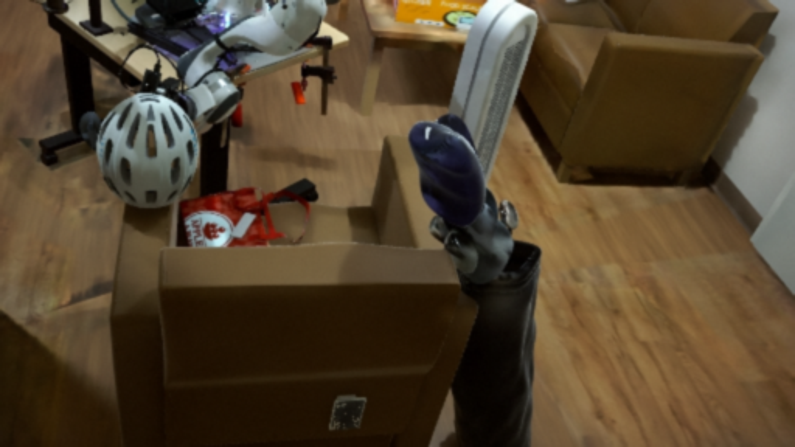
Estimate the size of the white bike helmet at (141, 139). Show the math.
True span ≈ 23.9 cm
Edge pixels: (122, 101), (173, 201)
Span in the image = √((173 - 122)² + (201 - 101)²) = 112 px
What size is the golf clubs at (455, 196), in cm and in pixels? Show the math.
True span ≈ 35.5 cm
Edge pixels: (425, 121), (489, 280)
Span in the image = √((489 - 425)² + (280 - 121)²) = 171 px
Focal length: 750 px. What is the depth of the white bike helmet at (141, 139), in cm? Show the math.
Distance from the camera = focal length · true span / span in the image = 750 · 23.9 / 112 = 160.0 cm
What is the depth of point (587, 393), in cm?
242.6
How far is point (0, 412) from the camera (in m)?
2.003
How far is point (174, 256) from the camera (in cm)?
139.0
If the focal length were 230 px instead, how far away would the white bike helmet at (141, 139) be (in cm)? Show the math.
Distance from the camera = focal length · true span / span in the image = 230 · 23.9 / 112 = 49.1 cm
